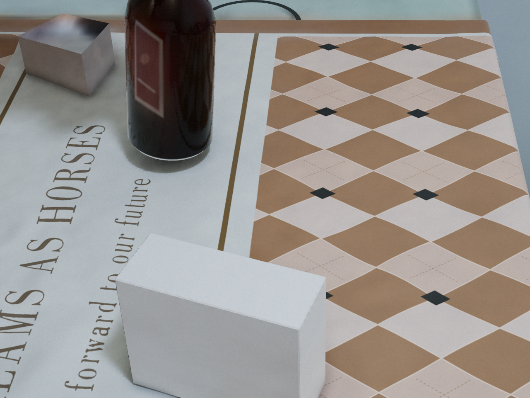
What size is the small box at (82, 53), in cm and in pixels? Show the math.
Physical size ≈ 9.3 cm
Edges: (24, 32), (114, 65)
Size in the image = √((114 − 24)² + (65 − 32)²) = 96 px
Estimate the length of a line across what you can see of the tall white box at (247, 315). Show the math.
Physical size ≈ 12.8 cm
Edges: (121, 315), (325, 316)
Size in the image = √((325 − 121)² + (316 − 315)²) = 204 px
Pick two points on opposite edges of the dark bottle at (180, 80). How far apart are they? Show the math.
Physical size ≈ 7.3 cm
Edges: (125, 80), (214, 80)
Size in the image = 214 − 125 = 89 px
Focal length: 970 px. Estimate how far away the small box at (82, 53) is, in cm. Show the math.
Distance = focal length × physical size ÷ size in the image = 970 × 9.3 ÷ 96 = 94.0 cm
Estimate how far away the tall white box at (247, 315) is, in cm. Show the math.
Distance = focal length × physical size ÷ size in the image = 970 × 12.8 ÷ 204 = 60.9 cm
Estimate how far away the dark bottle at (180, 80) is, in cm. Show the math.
Distance = focal length × physical size ÷ size in the image = 970 × 7.3 ÷ 89 = 79.6 cm
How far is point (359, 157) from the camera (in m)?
0.836
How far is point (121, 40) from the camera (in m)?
1.019
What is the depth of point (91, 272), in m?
0.732
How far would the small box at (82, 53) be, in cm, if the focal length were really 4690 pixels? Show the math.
Distance = focal length × physical size ÷ size in the image = 4690 × 9.3 ÷ 96 = 454.3 cm
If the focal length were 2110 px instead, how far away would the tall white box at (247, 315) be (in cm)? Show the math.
Distance = focal length × physical size ÷ size in the image = 2110 × 12.8 ÷ 204 = 132.4 cm
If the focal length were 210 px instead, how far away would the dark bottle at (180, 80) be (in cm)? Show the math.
Distance = focal length × physical size ÷ size in the image = 210 × 7.3 ÷ 89 = 17.2 cm
